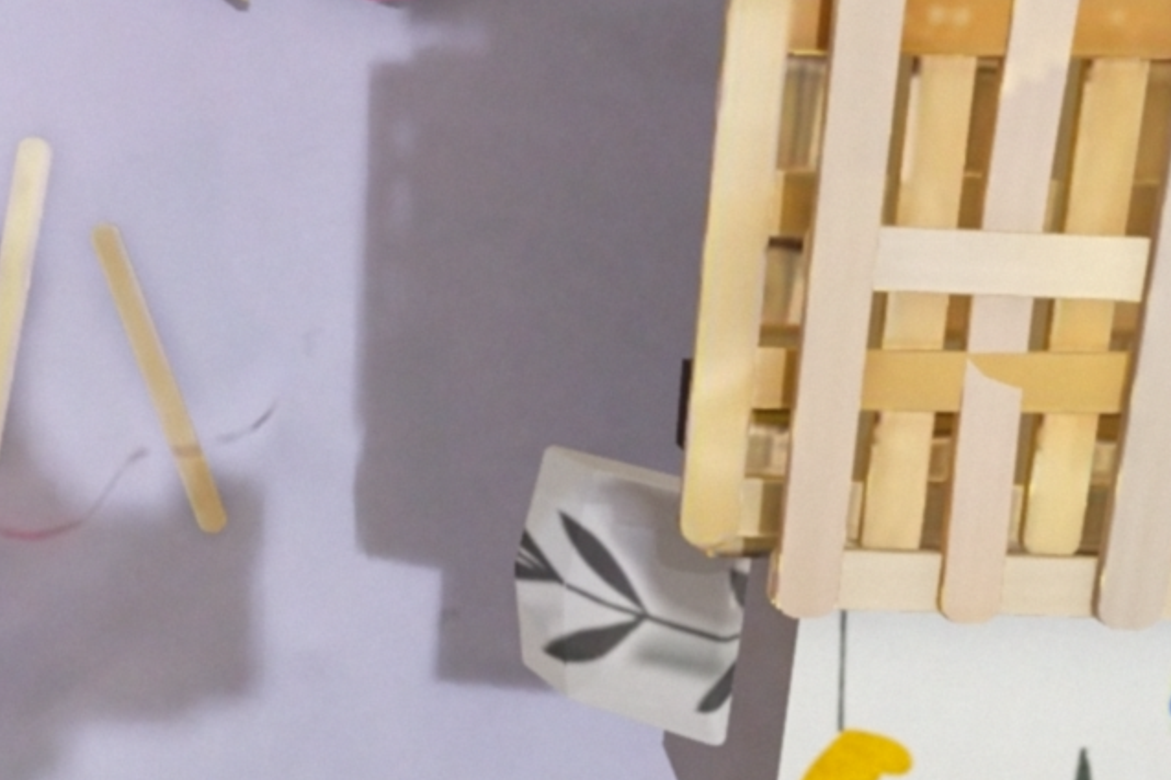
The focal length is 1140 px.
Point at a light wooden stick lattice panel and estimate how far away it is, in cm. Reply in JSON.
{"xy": [837, 267], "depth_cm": 16.0}
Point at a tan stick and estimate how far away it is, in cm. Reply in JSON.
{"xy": [146, 354], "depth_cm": 35.9}
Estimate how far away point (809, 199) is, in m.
0.167
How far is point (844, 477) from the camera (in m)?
0.166
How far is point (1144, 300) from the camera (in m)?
0.164
